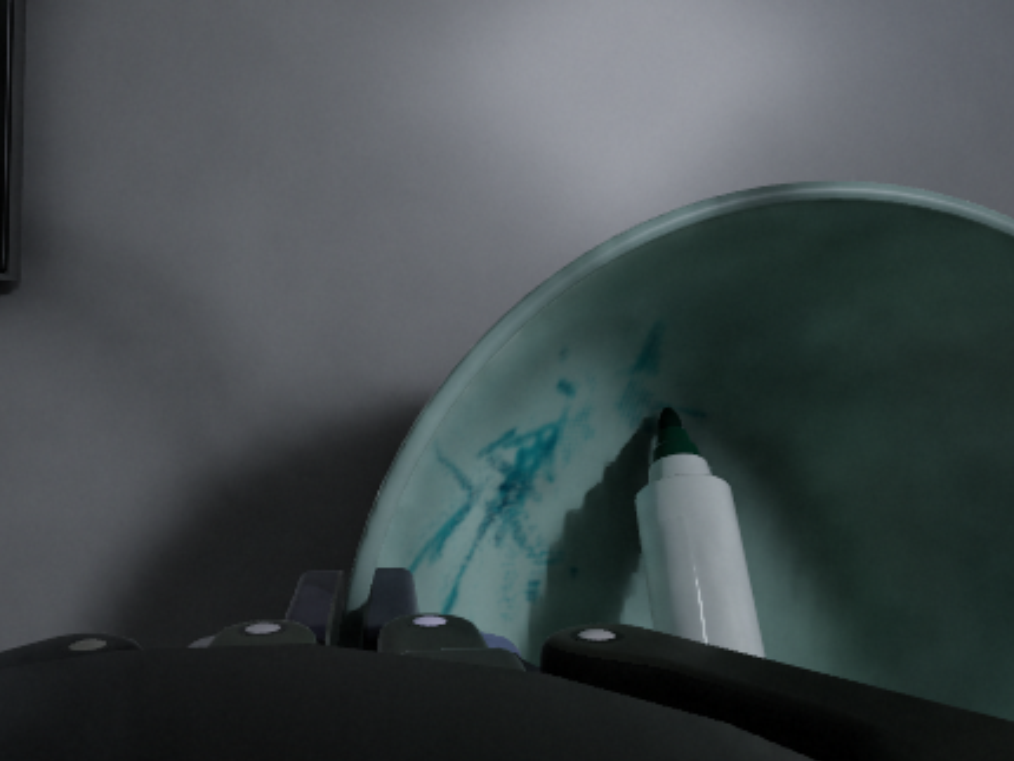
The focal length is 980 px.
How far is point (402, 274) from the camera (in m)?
0.231
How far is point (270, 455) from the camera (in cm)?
22.7
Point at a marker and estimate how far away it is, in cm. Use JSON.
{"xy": [675, 535], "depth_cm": 18.1}
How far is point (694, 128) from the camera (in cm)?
24.3
